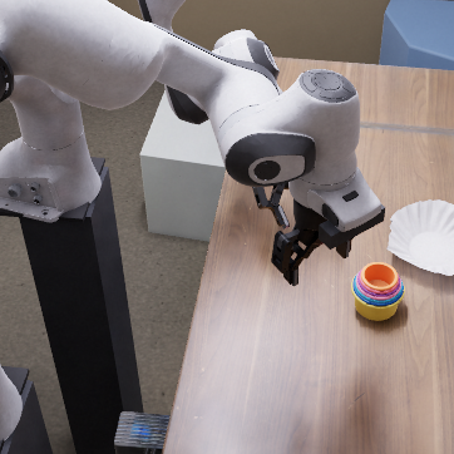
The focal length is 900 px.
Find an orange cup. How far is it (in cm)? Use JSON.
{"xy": [379, 280], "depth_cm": 149.5}
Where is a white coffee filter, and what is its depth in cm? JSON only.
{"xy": [428, 242], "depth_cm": 160.8}
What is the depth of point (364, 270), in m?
1.46
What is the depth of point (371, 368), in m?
1.41
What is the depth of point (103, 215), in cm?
176.3
